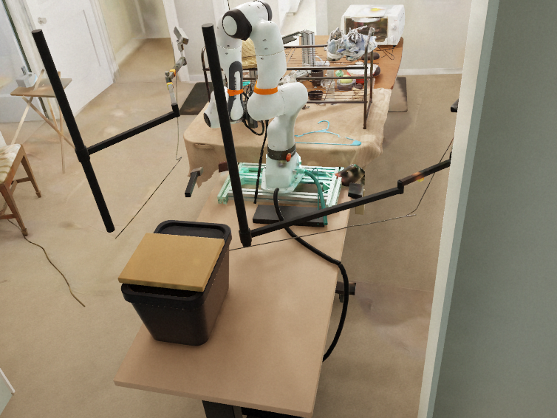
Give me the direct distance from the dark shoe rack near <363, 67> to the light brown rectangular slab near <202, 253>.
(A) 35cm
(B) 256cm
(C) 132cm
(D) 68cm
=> (C) 132cm
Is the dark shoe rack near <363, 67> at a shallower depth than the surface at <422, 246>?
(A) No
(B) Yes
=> (B) Yes
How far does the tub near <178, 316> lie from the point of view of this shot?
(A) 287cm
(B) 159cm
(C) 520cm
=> (B) 159cm
